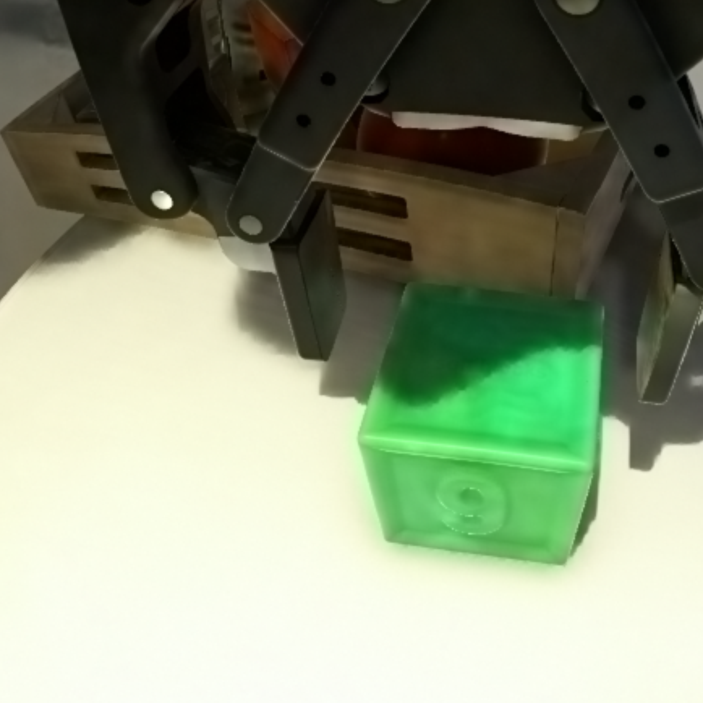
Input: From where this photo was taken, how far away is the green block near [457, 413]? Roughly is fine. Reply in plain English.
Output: Maybe 16 cm.
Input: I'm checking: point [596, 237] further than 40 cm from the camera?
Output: no
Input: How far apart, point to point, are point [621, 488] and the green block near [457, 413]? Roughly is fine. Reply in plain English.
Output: 7 cm or so.
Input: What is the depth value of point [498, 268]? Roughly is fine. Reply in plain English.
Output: 23 cm.
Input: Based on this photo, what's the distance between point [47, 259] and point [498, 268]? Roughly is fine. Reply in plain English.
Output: My estimate is 23 cm.
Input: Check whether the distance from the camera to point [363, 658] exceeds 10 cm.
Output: yes
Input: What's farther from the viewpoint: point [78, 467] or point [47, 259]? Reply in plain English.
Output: Point [47, 259], by depth.
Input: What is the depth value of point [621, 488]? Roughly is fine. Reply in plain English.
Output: Roughly 19 cm from the viewpoint.
